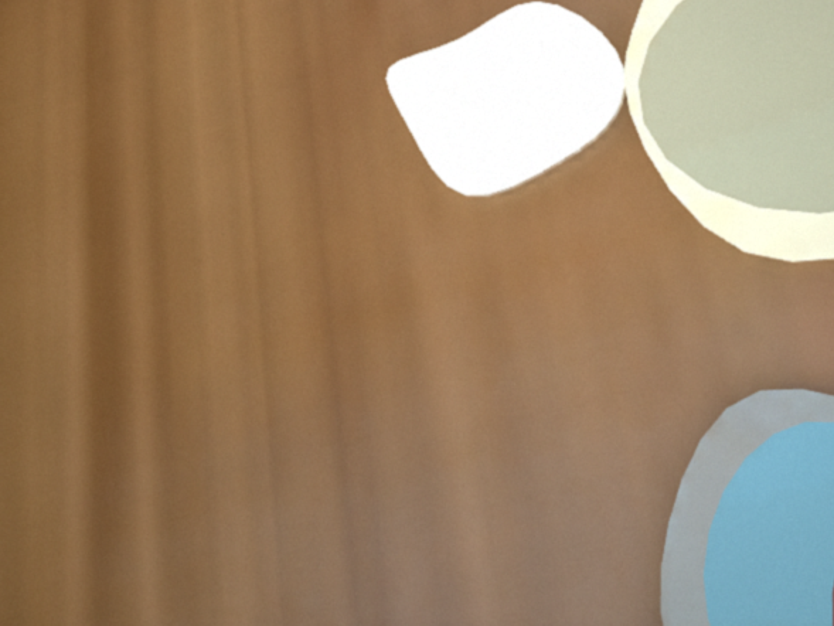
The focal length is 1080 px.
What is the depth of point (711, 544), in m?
0.13
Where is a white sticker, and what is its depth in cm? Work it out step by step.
Pixel: (493, 131)
Edges: (417, 144), (613, 46)
Span in the image = sqrt((613 - 417)^2 + (144 - 46)^2) = 219 px
True span ≈ 3.3 cm
Depth = focal length * true span / span in the image = 1080 * 3.3 / 219 = 16.3 cm
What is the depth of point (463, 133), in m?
0.16
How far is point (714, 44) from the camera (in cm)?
15.2
